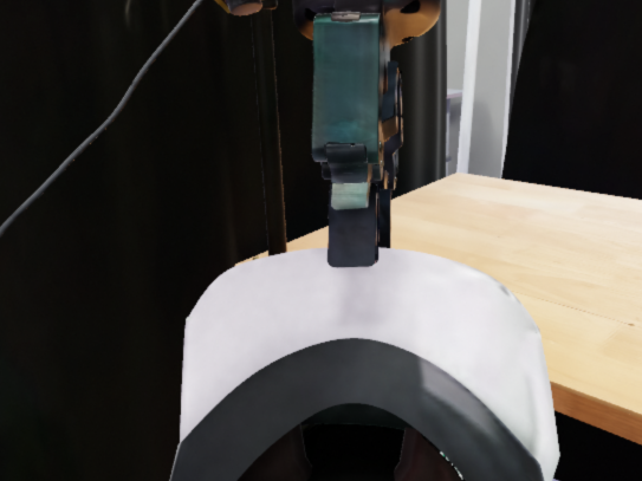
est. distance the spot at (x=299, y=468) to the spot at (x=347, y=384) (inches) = 2
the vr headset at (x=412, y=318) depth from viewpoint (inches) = 11
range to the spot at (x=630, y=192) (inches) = 48
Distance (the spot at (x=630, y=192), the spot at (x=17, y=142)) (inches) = 46
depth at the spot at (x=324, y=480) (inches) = 11
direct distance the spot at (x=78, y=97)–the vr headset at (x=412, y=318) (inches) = 18
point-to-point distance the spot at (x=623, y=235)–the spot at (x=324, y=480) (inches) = 27
